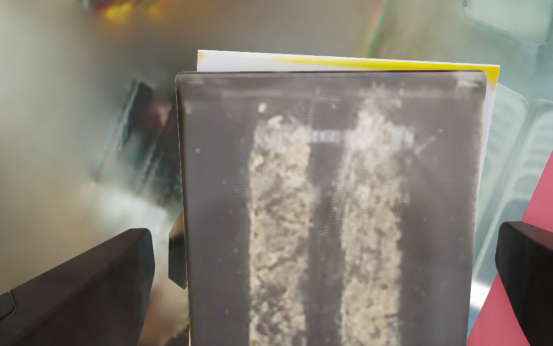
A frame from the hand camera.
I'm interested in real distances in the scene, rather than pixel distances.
Between the point at [516, 221] and the point at [328, 144], the distance is 4.1 cm.
The estimated distance from the point at [200, 81] to the point at [211, 223] is 2.9 cm.
The z-distance from the camera to the point at [207, 180] is 10.8 cm.
